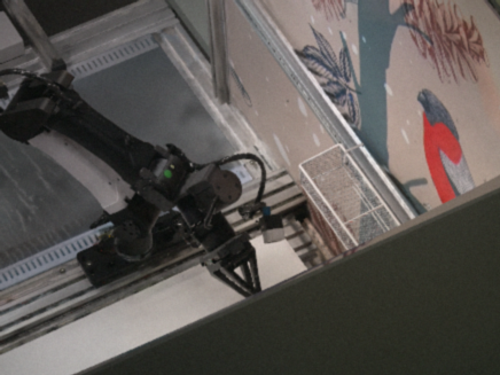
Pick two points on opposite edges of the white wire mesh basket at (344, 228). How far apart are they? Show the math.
Actual span ≈ 9.7 cm
Opposite edges: (322, 214), (369, 180)
Span in pixels = √((369 − 322)² + (214 − 180)²) = 58 px
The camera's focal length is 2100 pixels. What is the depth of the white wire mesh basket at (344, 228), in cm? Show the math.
Depth = focal length × actual span / span in pixels = 2100 × 9.7 / 58 = 351.2 cm
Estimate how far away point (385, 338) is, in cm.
265.7
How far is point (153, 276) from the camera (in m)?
3.647
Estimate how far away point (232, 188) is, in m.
3.410
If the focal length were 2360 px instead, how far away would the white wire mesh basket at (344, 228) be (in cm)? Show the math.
Depth = focal length × actual span / span in pixels = 2360 × 9.7 / 58 = 394.7 cm
